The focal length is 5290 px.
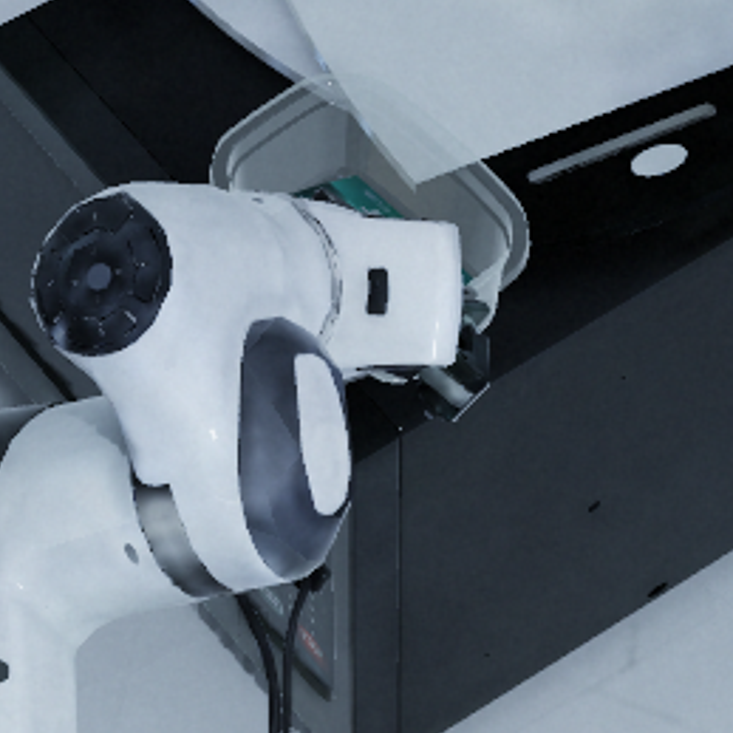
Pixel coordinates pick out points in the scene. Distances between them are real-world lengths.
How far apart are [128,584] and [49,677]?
5.2cm

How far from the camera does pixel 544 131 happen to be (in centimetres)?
267.2

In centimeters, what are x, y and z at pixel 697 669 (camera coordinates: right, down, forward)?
(18.1, 16.6, 289.8)

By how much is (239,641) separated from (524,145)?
0.36m

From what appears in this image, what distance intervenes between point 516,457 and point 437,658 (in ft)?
0.50

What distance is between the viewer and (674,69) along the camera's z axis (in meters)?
2.69

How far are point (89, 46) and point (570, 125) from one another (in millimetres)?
257

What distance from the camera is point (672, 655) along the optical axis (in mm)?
2903

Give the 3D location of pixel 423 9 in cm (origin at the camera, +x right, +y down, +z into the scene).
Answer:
(2.9, -18.3, 271.8)

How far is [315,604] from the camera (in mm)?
2739

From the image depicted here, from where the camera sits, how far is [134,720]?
2.88 m

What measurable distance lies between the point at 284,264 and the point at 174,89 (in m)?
0.45

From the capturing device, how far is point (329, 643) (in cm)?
275.2

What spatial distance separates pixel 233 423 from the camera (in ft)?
7.31

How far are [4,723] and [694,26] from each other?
666mm

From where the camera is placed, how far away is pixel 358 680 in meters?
2.75

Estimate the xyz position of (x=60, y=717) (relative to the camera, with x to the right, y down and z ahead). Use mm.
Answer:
(-130, 150, 2258)

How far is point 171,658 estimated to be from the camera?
2.90 metres
